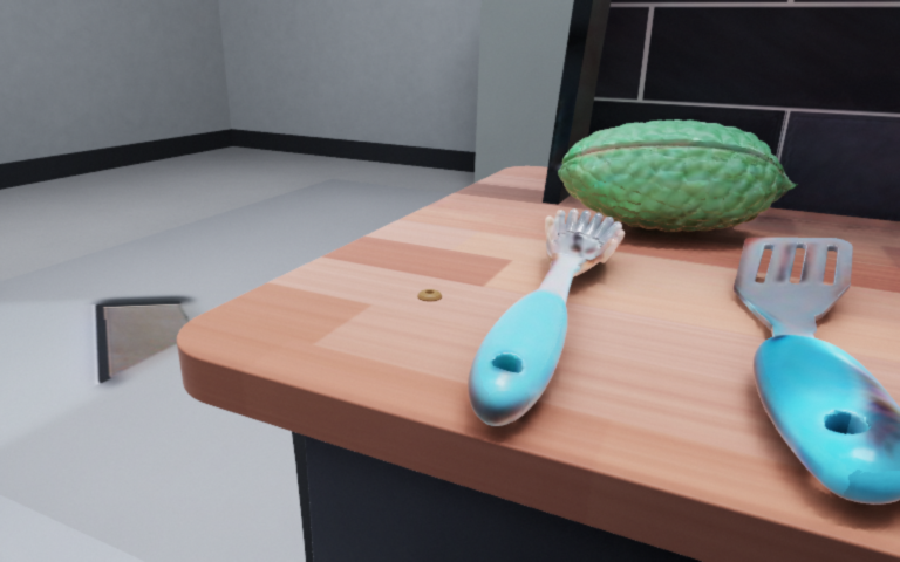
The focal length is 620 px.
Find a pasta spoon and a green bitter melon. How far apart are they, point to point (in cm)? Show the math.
Pasta spoon: at (511, 350), depth ≈ 12.9 cm
Green bitter melon: at (612, 162), depth ≈ 23.8 cm
Gap in the image plane ≈ 7.8 cm
Depth gap = 23.8 − 12.9 = 10.9 cm
Distance = √(gap in the image plane² + depth gap²) = √(7.8² + 10.9²) = 13.4 cm
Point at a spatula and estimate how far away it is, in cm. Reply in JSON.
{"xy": [829, 430], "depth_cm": 10.7}
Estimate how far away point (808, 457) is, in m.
0.11
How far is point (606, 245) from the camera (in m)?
0.20
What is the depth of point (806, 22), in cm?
27.8
